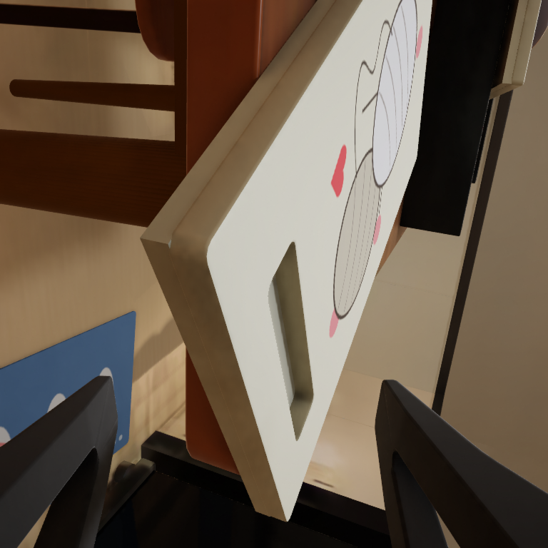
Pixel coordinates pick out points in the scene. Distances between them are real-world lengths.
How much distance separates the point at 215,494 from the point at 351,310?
141.0 centimetres

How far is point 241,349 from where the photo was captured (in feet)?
0.461

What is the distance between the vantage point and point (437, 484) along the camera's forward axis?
82 millimetres

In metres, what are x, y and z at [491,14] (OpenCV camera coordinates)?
(0.174, -0.207, 0.430)

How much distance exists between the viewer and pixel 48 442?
8.2cm

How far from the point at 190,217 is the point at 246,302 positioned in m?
0.030

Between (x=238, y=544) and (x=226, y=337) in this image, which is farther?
(x=238, y=544)

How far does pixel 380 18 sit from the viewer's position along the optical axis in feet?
0.681

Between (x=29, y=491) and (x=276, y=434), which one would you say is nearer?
(x=29, y=491)

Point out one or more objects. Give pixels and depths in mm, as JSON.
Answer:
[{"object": "cream door panel", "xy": [274, 248], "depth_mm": 148}]

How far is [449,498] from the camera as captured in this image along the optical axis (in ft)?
0.255

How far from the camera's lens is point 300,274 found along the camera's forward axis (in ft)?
0.582

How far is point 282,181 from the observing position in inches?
5.65

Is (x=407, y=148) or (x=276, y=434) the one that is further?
(x=407, y=148)

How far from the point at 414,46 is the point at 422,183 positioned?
0.213 metres

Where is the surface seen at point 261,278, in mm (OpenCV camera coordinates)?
(-3, 1, 143)

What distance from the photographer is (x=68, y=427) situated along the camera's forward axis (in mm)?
88

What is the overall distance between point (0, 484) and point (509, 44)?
1.488ft
